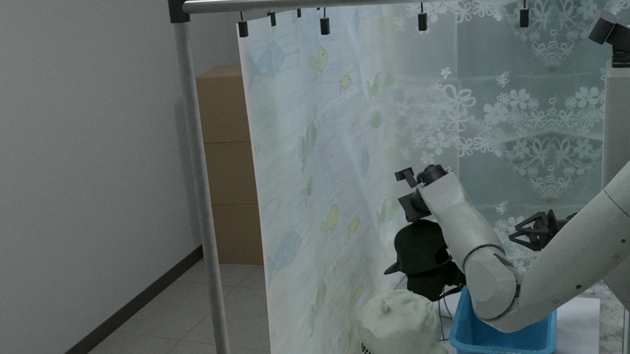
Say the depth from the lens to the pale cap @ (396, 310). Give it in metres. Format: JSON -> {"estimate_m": 1.62}
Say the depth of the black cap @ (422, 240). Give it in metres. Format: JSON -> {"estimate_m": 1.94}
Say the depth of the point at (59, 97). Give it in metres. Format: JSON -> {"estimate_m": 3.34}
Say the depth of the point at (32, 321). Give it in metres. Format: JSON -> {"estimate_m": 3.23}
